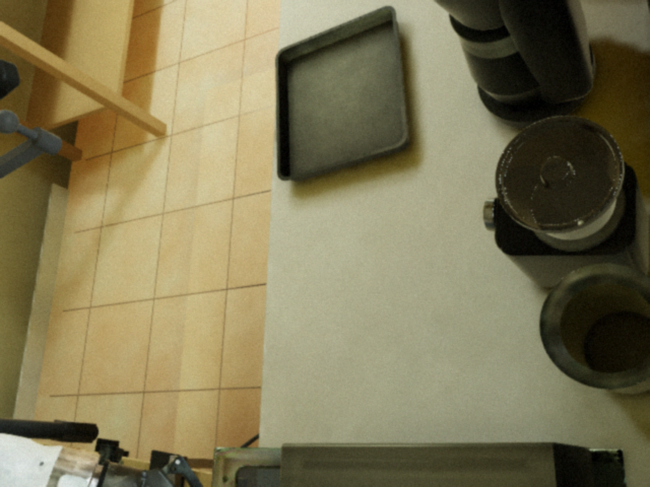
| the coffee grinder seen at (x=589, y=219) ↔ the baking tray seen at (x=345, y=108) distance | 0.61 m |
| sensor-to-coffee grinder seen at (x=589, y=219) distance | 0.63 m |
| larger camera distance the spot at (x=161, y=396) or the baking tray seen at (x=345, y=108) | the spot at (x=161, y=396) |
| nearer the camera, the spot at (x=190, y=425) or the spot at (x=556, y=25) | the spot at (x=556, y=25) |
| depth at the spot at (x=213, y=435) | 2.24 m |
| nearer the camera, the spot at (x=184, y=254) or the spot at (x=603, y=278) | the spot at (x=603, y=278) |
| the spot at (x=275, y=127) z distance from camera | 1.23 m |
